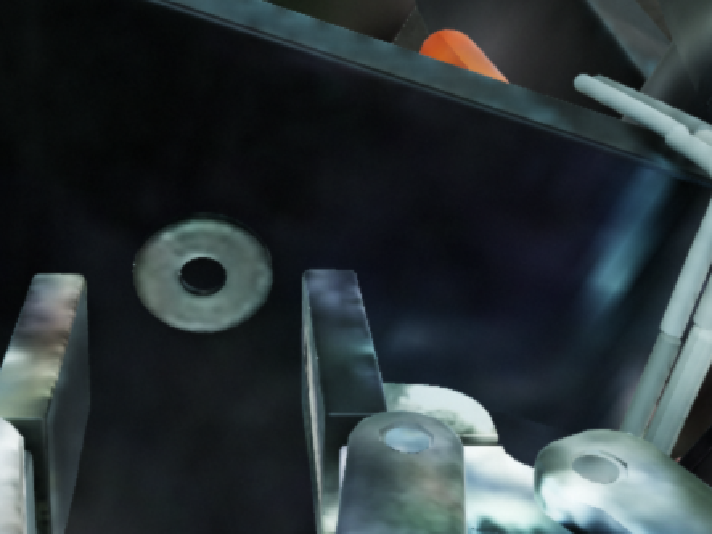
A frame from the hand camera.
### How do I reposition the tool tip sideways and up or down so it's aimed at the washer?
right 0.3 inches; up 0.2 inches

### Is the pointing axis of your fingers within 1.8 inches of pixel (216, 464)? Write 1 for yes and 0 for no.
1

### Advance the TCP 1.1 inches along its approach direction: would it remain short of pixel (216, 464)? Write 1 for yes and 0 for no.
0

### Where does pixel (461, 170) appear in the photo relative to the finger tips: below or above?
above

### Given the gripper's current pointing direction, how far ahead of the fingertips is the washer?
0.3 inches

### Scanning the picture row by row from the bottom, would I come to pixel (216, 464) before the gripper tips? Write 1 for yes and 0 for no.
1

